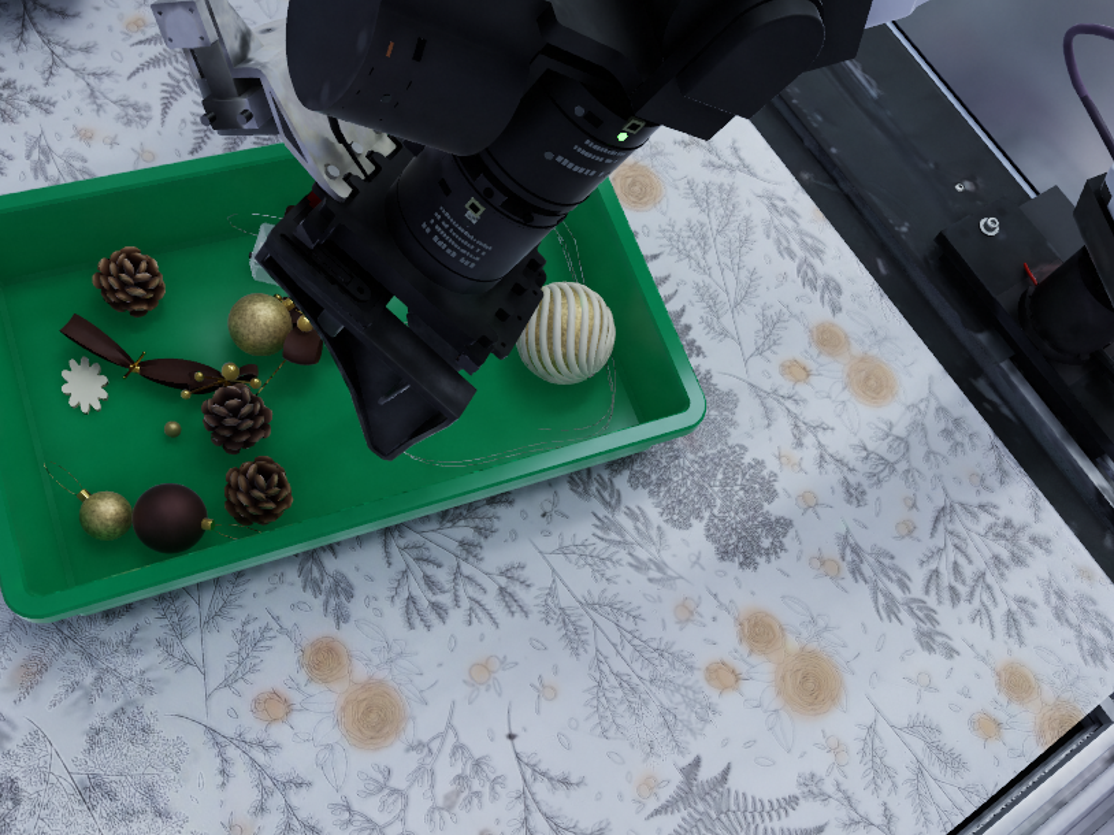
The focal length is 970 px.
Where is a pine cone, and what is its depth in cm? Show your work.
Position in the image: (263, 482)
Edges: (224, 504), (287, 481)
Span in pixels = sqrt((287 - 224)**2 + (504 - 481)**2) = 67 px
Real span ~ 3.8 cm
Distance from the camera = focal length * real span / span in pixels = 970 * 3.8 / 67 = 55.0 cm
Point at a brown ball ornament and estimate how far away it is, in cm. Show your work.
Position in the image: (177, 529)
Edges: (138, 537), (201, 499)
Span in pixels = sqrt((201 - 138)**2 + (537 - 499)**2) = 74 px
Real span ~ 3.9 cm
Distance from the camera = focal length * real span / span in pixels = 970 * 3.9 / 74 = 51.1 cm
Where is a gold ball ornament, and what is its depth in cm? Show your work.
Position in the image: (256, 320)
Edges: (257, 355), (262, 293)
Span in pixels = sqrt((262 - 257)**2 + (355 - 293)**2) = 62 px
Real span ~ 3.7 cm
Distance from the camera = focal length * real span / span in pixels = 970 * 3.7 / 62 = 57.9 cm
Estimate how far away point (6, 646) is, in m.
0.533
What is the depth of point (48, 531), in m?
0.540
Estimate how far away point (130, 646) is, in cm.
54.3
